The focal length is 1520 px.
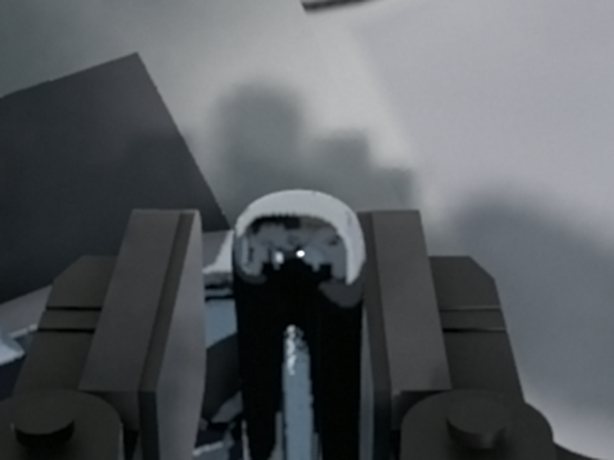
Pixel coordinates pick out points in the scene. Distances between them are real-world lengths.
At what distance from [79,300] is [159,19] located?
0.190 ft

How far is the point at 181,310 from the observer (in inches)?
5.73

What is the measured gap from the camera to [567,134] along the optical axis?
0.200 meters

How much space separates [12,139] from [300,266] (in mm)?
83

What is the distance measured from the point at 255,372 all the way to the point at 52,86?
7.5 cm

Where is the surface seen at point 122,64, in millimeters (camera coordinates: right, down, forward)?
(-24, -22, 199)

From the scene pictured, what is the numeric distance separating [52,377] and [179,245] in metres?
0.021

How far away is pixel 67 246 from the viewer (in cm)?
21.1

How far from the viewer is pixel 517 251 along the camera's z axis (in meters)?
0.209

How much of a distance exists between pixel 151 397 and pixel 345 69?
0.263 feet

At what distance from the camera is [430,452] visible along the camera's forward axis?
4.65 inches

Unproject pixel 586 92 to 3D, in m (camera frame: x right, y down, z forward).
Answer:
(0.036, -0.018, 0.198)

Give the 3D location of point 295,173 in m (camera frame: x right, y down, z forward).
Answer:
(-0.002, -0.008, 0.205)

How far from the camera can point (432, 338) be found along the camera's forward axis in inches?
5.31

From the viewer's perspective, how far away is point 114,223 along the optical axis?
0.209 m

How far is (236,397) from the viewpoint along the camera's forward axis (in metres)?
0.205

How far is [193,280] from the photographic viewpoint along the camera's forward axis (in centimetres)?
15.6

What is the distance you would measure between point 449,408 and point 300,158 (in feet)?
0.288
